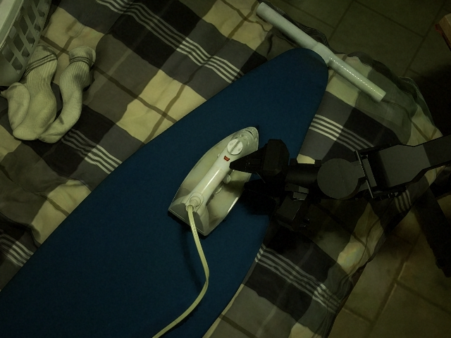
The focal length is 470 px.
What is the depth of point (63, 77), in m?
1.00
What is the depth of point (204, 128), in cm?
98.2
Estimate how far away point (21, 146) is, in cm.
99.9
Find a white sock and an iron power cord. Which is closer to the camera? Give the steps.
White sock: at (72, 108), depth ≈ 99.5 cm
Iron power cord: at (194, 199), depth ≈ 81.0 cm
Comparison: 81.0 < 99.5
Closer: iron power cord
